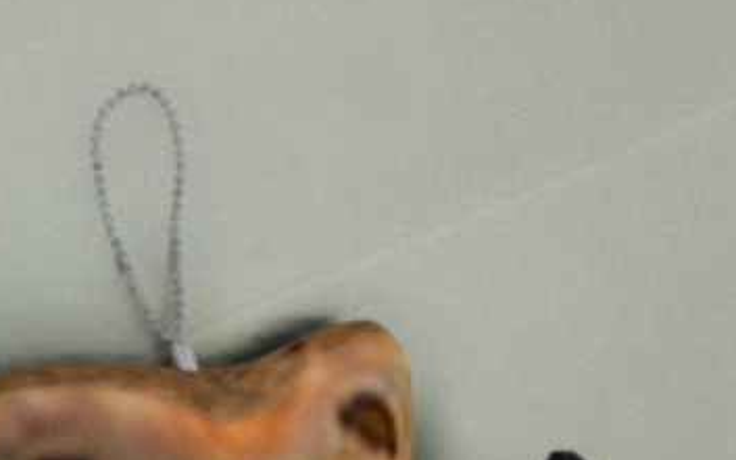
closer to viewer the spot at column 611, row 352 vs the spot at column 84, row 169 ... the spot at column 84, row 169
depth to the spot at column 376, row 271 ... 0.16 m
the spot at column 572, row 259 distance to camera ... 0.18 m
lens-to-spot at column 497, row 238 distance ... 0.17 m
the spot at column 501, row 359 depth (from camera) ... 0.18 m
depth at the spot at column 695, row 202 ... 0.19 m
